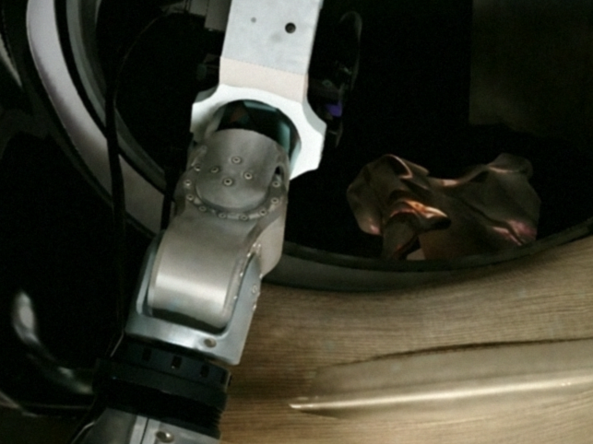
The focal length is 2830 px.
Question: Distance of the point at (517, 157) from the lens, in meters? Reply in plain English.
Answer: Measured from the camera, the point at (517, 157) is 2.17 metres away.

Question: camera to the point at (196, 193) distance pls
Give it in meters. Reply in plain English.
Answer: Along the camera's viewing axis, the point at (196, 193) is 1.43 metres out.

Question: what is distance of the point at (5, 27) to the camera
Give it in meters. Reply in plain English.
Answer: The camera sees the point at (5, 27) at a depth of 1.77 metres.

Question: What's the range from the camera to the point at (159, 442), in meters? Reply in plain English.
Answer: The point at (159, 442) has a depth from the camera of 1.38 metres.

Question: How far is the point at (570, 175) from me, looking through this camera, in meters? Reply in plain English.
Answer: The point at (570, 175) is at a depth of 2.21 metres.

Question: Does the gap between the lens and the point at (417, 86) exceed 3 metres? Write 1 for yes and 0 for no.
Answer: 0

Question: Please tell me the depth of the point at (566, 174) as seen from the camera. Give it in meters. Reply in plain English.
Answer: The distance between the camera and the point at (566, 174) comes out to 2.21 metres.

Question: How far would I have to move to get from the point at (566, 174) to the point at (417, 86) in a straight line, in meters? Reply in plain English.
Answer: The vector from the point at (566, 174) to the point at (417, 86) has a length of 0.17 metres.

